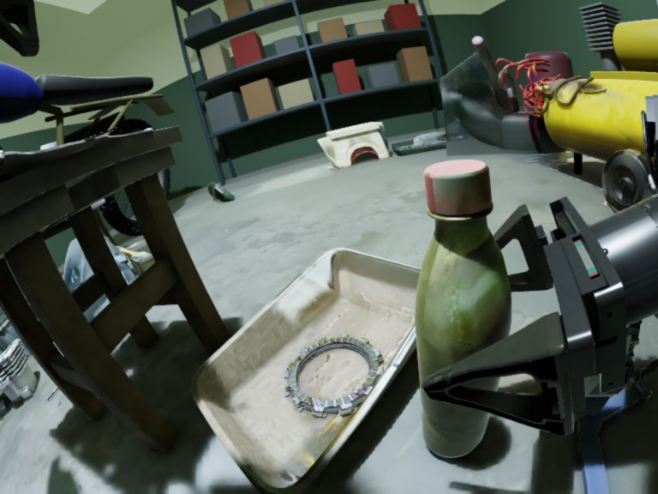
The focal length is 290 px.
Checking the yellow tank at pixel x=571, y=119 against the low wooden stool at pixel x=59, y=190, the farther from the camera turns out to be the yellow tank.
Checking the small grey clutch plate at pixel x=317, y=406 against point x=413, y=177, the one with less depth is the small grey clutch plate at pixel x=317, y=406.
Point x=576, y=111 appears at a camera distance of 501 mm.
